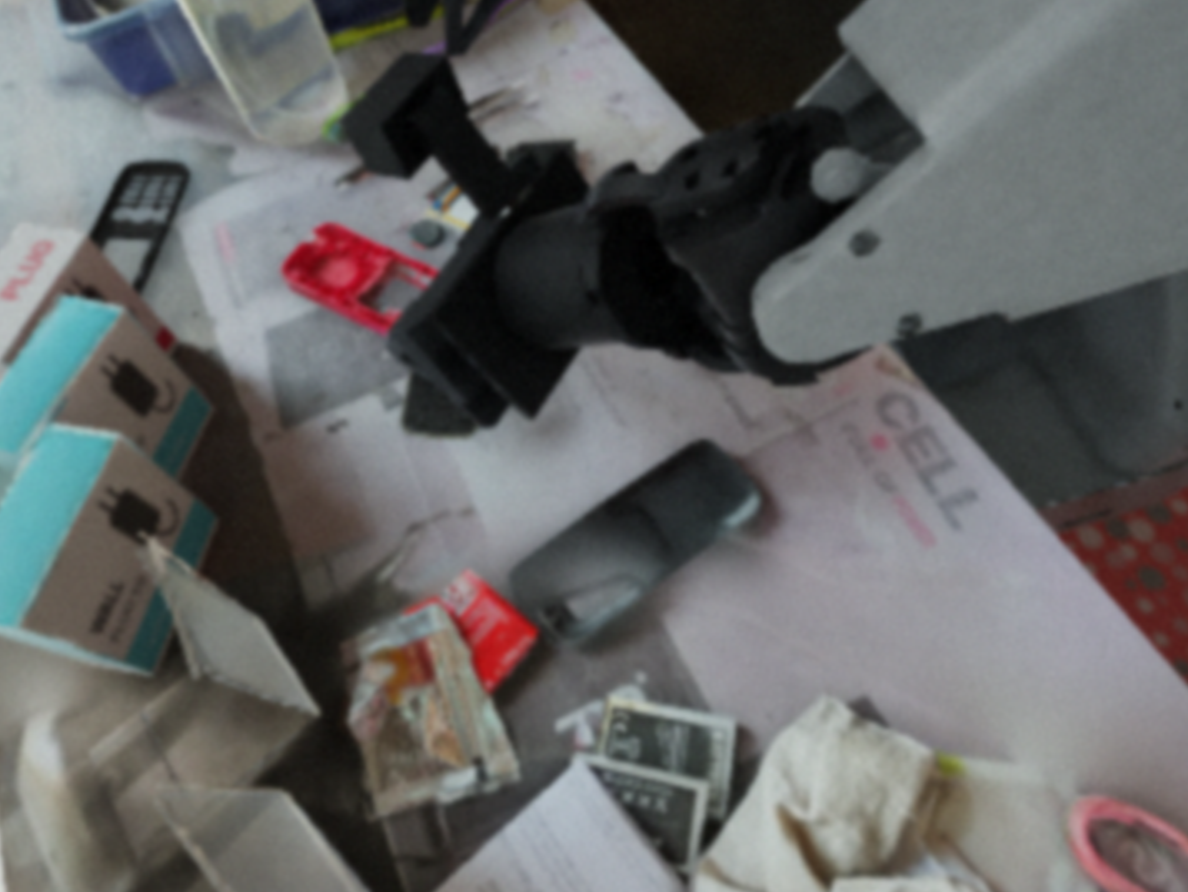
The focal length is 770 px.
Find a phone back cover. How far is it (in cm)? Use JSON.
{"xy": [597, 590], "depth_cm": 34.0}
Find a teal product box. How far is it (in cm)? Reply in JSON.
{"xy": [88, 384], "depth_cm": 32.1}
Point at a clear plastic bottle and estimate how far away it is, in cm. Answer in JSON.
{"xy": [231, 11], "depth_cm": 42.6}
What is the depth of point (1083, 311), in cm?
90.9
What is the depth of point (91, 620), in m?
0.30
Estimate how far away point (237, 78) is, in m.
0.46
